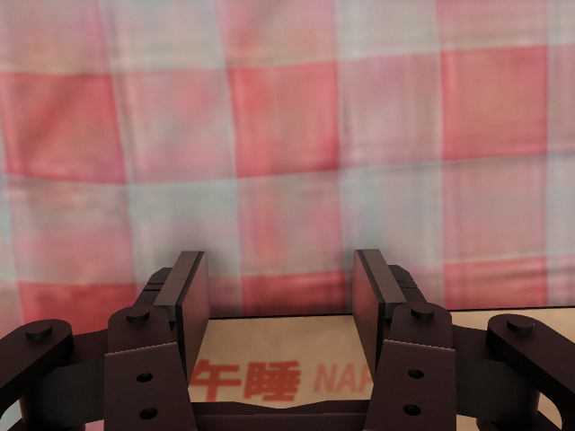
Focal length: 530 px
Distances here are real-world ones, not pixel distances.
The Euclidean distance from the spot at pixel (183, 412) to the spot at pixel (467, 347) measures 0.06 m.
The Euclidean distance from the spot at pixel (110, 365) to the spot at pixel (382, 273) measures 0.07 m.
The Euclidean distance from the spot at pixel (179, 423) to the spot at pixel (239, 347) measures 0.09 m.
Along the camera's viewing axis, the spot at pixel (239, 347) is 0.16 m out.
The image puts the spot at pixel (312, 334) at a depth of 0.16 m.
